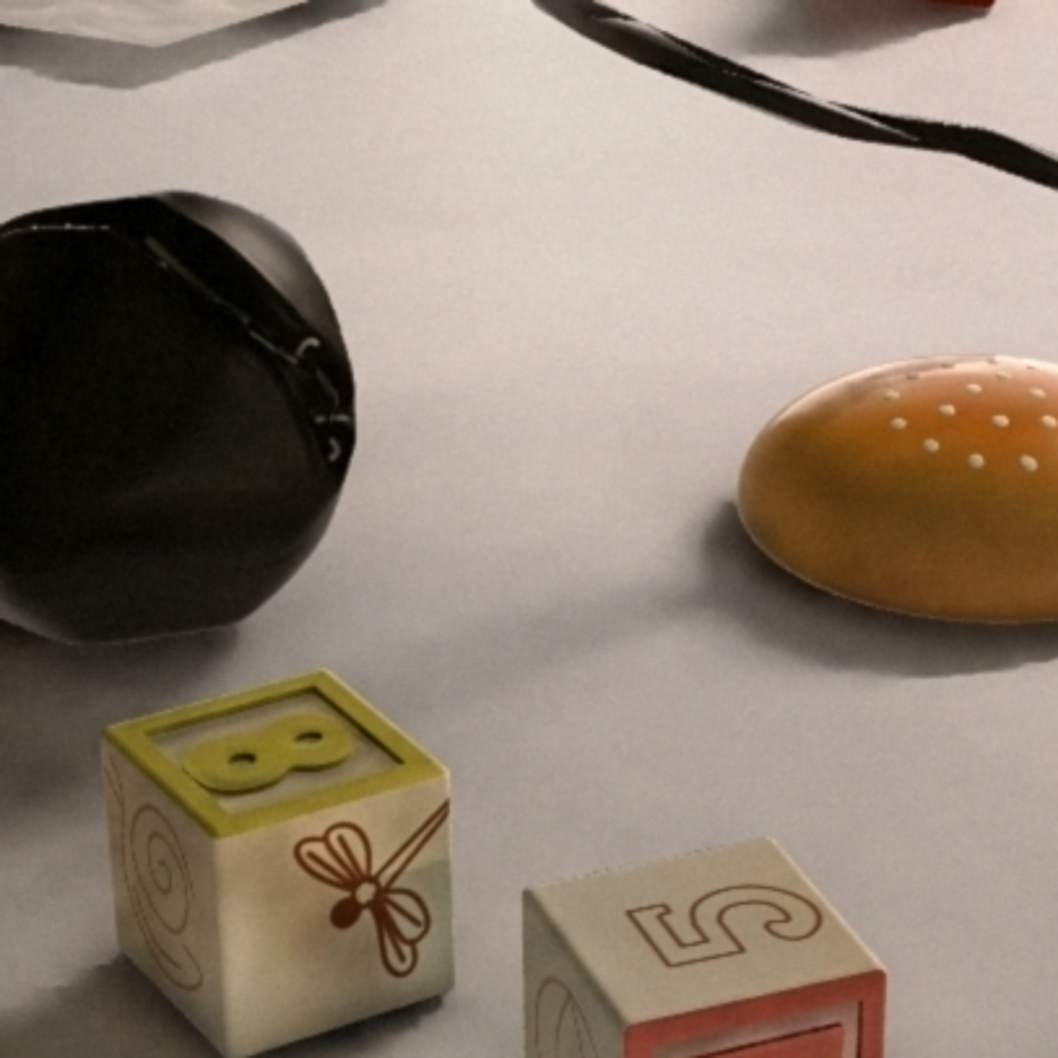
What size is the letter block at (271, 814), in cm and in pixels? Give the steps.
Actual size ≈ 4.1 cm
Edges: (238, 691), (329, 1029)
Size in pixels = √((329 − 238)² + (1029 − 691)²) = 350 px
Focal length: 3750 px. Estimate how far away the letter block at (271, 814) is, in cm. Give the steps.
Depth = focal length × actual size ÷ size in pixels = 3750 × 4.1 ÷ 350 = 43.9 cm
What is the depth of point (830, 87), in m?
0.727
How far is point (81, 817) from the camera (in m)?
0.475
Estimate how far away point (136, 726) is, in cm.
43.2
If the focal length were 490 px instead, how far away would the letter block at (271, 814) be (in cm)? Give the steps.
Depth = focal length × actual size ÷ size in pixels = 490 × 4.1 ÷ 350 = 5.7 cm
